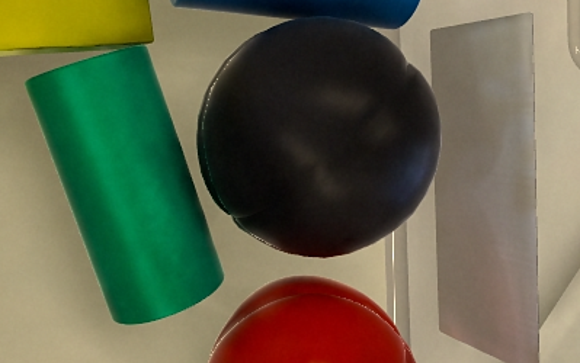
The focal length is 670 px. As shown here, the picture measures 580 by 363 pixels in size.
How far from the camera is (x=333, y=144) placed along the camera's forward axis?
13.3 cm

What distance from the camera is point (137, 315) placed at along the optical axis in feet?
0.499

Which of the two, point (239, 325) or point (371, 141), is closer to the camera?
point (371, 141)

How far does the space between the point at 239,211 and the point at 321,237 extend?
19mm

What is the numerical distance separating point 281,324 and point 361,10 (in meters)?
0.078

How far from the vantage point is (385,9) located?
0.165 metres

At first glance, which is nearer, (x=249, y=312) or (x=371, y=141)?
(x=371, y=141)

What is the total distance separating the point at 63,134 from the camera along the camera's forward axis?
144mm

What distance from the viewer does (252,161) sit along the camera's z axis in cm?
13.7

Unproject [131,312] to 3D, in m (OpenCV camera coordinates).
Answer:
(-0.036, 0.030, 0.152)

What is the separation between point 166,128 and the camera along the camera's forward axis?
0.152 meters

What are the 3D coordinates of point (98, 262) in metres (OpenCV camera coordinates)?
(-0.044, 0.018, 0.152)

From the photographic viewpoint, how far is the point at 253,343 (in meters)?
0.149

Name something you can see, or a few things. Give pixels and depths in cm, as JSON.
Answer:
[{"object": "green cylinder", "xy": [160, 231], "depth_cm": 14.9}, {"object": "black ball", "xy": [298, 105], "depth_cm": 13.2}]

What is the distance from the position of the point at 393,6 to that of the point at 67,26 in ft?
0.256

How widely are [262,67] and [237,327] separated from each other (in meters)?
0.061

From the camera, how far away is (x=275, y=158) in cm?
13.4
